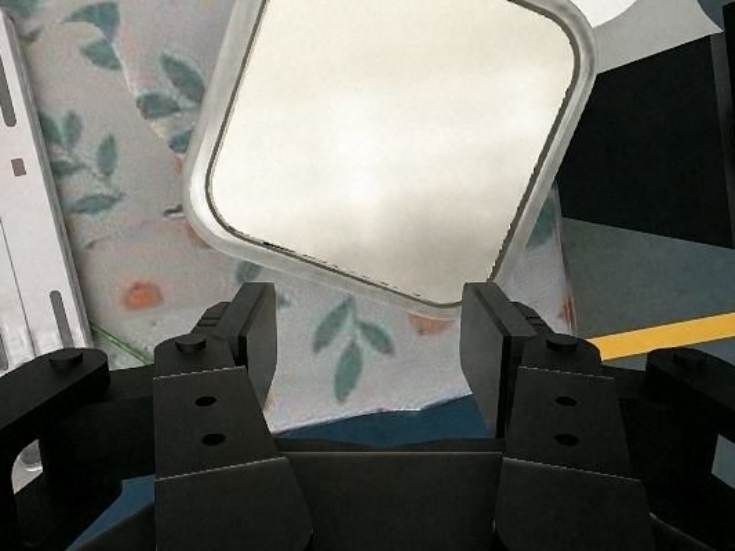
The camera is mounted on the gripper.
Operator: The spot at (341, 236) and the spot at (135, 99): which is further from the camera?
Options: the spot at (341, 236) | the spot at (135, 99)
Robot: the spot at (135, 99)
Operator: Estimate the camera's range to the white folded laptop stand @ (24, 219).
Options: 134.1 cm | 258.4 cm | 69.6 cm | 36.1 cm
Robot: 36.1 cm
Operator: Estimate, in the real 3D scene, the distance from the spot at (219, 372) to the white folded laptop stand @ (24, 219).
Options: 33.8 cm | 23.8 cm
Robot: 33.8 cm
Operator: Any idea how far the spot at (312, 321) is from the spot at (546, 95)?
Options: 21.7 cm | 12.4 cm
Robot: 21.7 cm
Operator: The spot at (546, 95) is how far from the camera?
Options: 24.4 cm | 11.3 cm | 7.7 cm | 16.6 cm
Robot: 24.4 cm
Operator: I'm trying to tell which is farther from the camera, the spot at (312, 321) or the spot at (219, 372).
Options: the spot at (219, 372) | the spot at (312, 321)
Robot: the spot at (312, 321)
